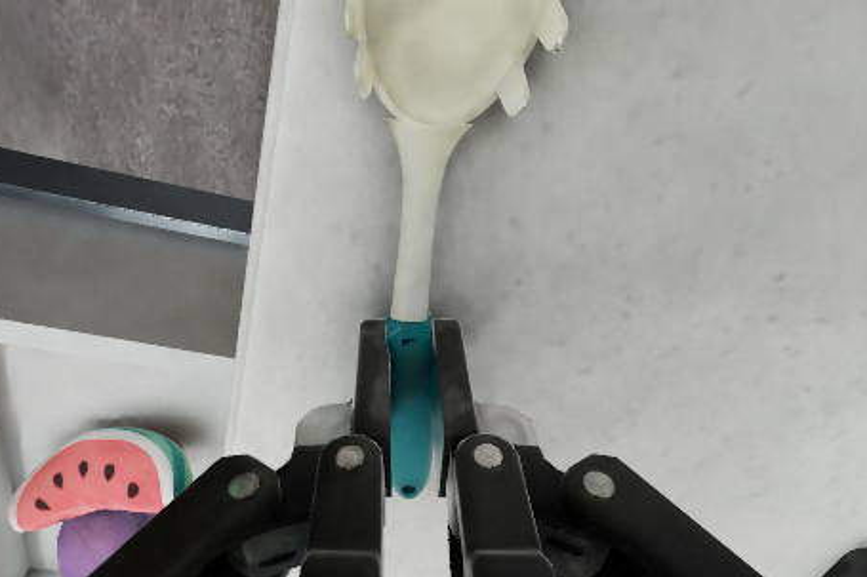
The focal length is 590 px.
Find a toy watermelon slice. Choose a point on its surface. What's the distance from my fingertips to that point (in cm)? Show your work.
Where the fingertips would meet: pixel (408, 348), depth ≈ 14.8 cm
Toy watermelon slice: pixel (126, 477), depth ≈ 36.4 cm
Ahead = object depth - fingertip depth = 36.4 - 14.8 = 21.6 cm
Right of the fingertips ≈ -16.5 cm
Down from the fingertips ≈ 9.6 cm
Distance = sqrt(ahead^2 + right^2 + down^2) = sqrt(21.6^2 + (-16.5)^2 + 9.6^2) = 28.8 cm
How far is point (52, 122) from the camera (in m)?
1.006
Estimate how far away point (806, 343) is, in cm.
15.6
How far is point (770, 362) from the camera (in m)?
0.160
